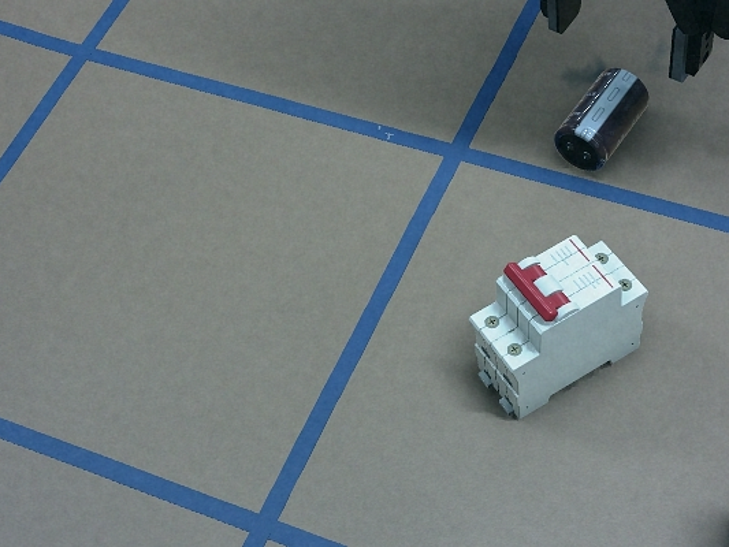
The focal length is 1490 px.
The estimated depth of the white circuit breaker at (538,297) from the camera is 26.1 in.
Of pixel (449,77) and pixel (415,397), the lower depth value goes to pixel (415,397).
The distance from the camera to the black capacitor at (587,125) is 30.4 in.
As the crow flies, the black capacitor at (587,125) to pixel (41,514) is 13.3 in.
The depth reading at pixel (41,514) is 28.0 in.
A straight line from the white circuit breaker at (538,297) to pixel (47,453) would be 10.1 in long.
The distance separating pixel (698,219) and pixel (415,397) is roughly 7.0 in.
